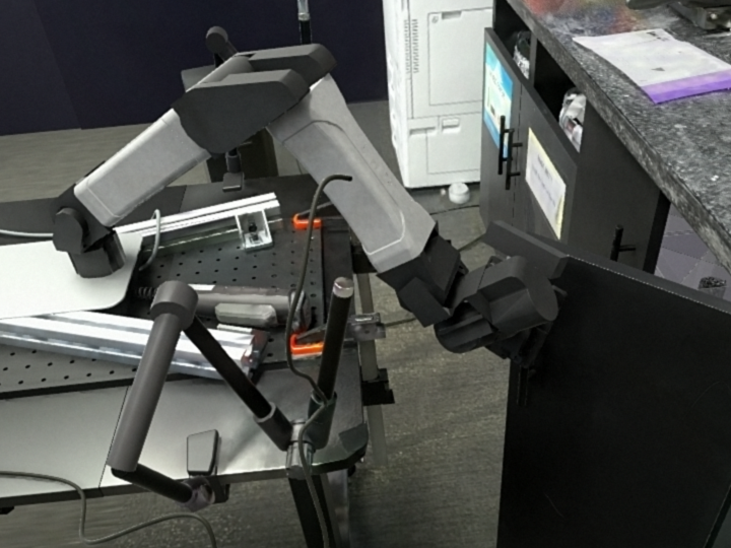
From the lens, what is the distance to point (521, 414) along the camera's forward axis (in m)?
0.995

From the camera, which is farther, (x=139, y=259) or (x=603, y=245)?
(x=603, y=245)

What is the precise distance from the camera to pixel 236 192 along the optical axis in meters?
1.111

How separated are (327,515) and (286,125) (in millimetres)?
742

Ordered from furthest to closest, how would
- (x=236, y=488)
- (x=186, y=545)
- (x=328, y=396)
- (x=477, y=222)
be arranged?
(x=477, y=222)
(x=236, y=488)
(x=186, y=545)
(x=328, y=396)

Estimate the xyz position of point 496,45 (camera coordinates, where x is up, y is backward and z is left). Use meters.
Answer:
(0.583, -1.780, -0.336)

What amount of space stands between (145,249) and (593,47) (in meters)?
0.813

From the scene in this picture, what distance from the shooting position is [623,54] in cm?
116.1

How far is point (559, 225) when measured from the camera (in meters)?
1.379

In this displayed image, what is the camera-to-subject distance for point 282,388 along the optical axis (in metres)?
0.747

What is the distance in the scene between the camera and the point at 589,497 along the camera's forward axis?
3.235 feet

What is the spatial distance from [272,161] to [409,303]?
1596mm

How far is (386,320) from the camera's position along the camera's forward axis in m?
1.999

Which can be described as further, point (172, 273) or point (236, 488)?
point (236, 488)

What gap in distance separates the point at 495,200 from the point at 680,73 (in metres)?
0.900

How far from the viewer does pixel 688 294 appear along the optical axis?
720 millimetres

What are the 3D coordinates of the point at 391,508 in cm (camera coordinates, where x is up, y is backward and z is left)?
(-51.9, -147.9, -5.7)
